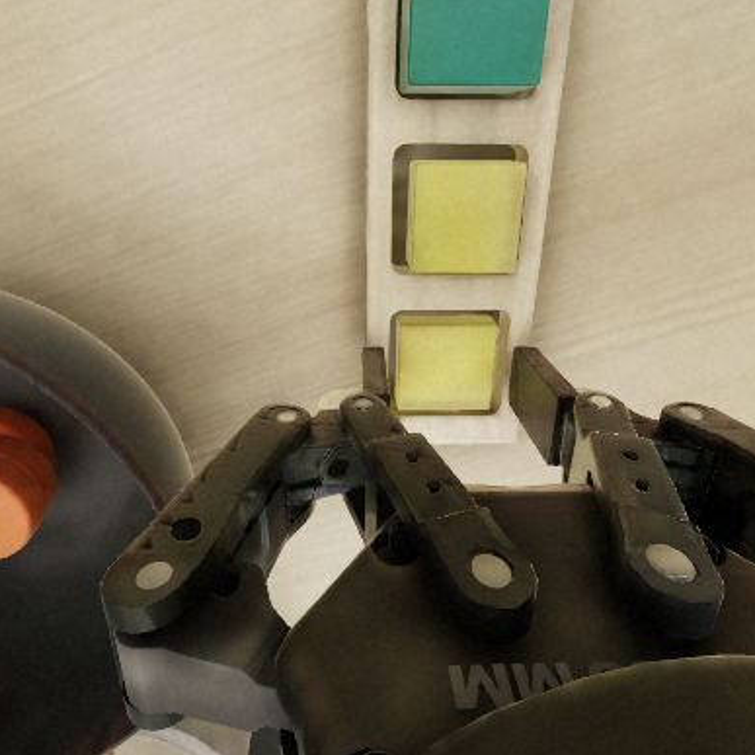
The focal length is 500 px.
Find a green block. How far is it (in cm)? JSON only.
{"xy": [482, 45], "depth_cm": 12.3}
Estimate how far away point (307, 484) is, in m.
0.117
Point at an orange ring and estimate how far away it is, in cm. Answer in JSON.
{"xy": [12, 420], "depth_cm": 17.7}
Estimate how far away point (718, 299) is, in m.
0.176
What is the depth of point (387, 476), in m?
0.090
